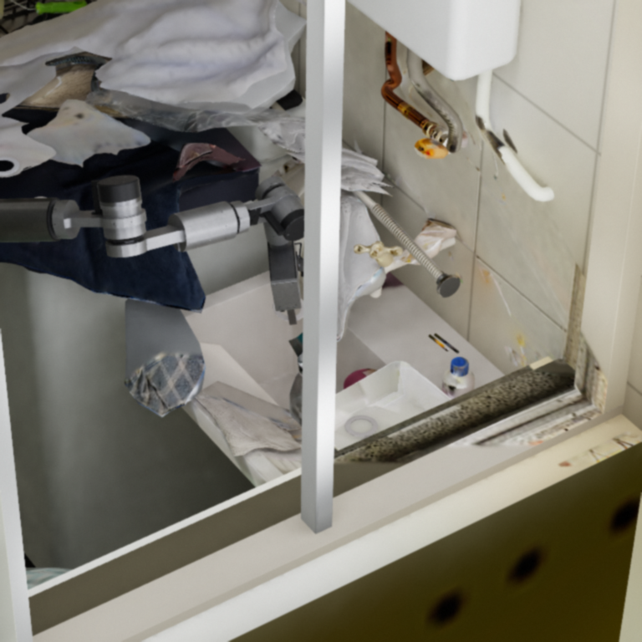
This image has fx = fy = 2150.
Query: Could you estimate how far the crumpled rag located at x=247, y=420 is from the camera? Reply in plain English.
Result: Estimated at 3.72 m.
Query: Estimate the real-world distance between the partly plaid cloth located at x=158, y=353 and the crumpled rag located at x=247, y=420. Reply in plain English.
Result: Somewhere around 0.21 m.
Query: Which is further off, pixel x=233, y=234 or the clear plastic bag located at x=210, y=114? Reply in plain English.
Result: I think the clear plastic bag located at x=210, y=114.
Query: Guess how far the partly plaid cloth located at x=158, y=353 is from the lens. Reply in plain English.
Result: About 3.78 m from the camera.
